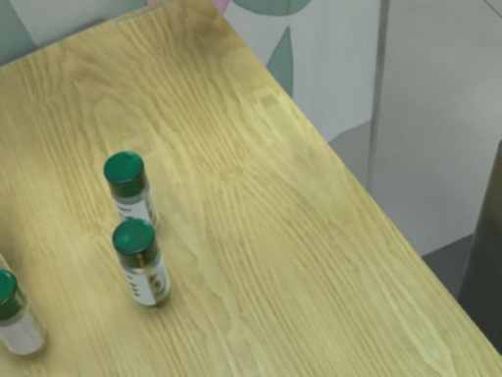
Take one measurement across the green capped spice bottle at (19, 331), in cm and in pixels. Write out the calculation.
Actual size ≈ 3.3 cm
Opposite edges: (4, 341), (40, 319)
Size in the image = sqrt((40 - 4)^2 + (341 - 319)^2) = 42 px
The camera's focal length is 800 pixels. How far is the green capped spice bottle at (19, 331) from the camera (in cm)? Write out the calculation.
Depth = focal length * actual size / size in the image = 800 * 3.3 / 42 = 62.9 cm
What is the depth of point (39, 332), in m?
0.68
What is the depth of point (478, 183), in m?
1.68
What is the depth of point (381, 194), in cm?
167.7
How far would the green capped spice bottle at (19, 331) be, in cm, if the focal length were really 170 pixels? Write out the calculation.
Depth = focal length * actual size / size in the image = 170 * 3.3 / 42 = 13.4 cm
